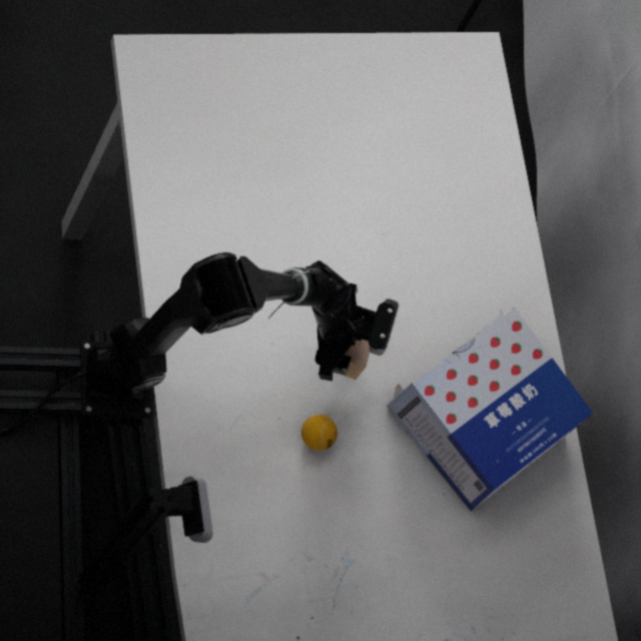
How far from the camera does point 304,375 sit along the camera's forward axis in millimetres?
3595

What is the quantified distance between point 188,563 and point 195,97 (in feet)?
2.62

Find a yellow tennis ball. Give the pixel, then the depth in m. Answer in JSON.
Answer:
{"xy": [315, 426], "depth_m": 3.511}

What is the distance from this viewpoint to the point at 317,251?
12.054 feet

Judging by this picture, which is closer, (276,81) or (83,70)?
(276,81)

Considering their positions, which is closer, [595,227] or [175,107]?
[175,107]

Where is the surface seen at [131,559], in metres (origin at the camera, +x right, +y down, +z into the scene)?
(-0.293, 0.371, 3.430)

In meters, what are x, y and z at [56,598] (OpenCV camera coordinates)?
(-0.404, 0.426, 3.381)

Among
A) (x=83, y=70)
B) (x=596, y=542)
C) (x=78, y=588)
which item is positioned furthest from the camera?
(x=83, y=70)

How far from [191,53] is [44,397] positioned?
0.67 meters

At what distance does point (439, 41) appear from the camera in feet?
12.71

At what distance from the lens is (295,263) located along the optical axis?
3656 mm

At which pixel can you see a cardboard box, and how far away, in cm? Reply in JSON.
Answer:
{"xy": [474, 406], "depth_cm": 352.0}

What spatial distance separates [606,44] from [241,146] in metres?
0.85

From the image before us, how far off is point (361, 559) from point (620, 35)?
1.19 metres

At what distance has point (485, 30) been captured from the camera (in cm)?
479.7

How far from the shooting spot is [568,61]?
14.195ft

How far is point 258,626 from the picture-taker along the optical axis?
135.26 inches

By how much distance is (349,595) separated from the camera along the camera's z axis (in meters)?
3.49
